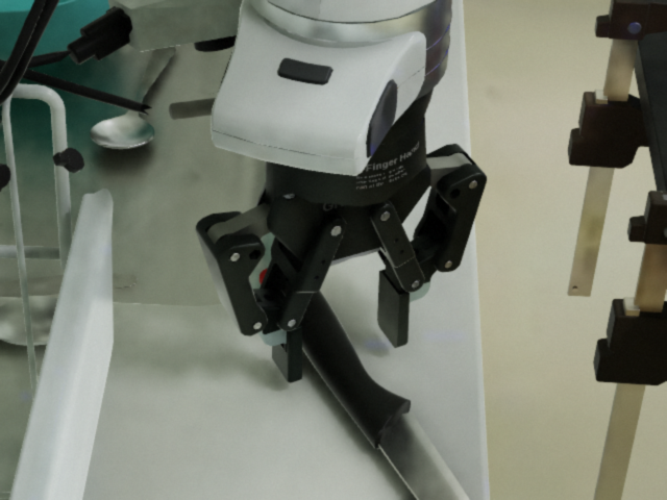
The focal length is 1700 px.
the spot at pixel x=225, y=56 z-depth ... 1.3 m.
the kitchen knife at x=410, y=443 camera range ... 0.8 m.
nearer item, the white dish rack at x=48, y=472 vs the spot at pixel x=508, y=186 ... The white dish rack at x=48, y=472.
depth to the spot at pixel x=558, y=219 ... 2.4 m.
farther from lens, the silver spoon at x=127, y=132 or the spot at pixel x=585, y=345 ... The spot at pixel x=585, y=345.
